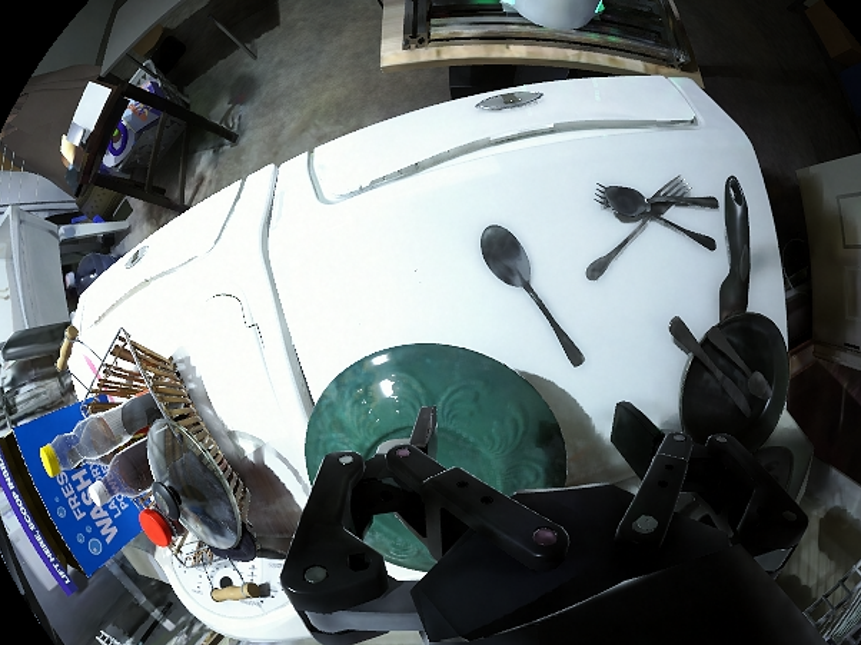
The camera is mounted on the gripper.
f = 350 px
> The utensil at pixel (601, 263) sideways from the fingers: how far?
Probably 12.1 cm right.
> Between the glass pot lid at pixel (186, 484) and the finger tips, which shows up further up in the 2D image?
The finger tips are further up in the 2D image.
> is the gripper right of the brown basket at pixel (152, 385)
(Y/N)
Y.
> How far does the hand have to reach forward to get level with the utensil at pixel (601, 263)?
Still 20.7 cm.
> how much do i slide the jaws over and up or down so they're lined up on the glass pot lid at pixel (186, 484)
The move is 34.6 cm left and 15.5 cm down.
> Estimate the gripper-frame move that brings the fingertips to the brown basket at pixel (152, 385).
In the end effector's own frame, reaching the brown basket at pixel (152, 385) takes a move of 42.1 cm left, 5.6 cm down and 13.5 cm forward.
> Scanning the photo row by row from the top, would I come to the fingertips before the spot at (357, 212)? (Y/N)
N.
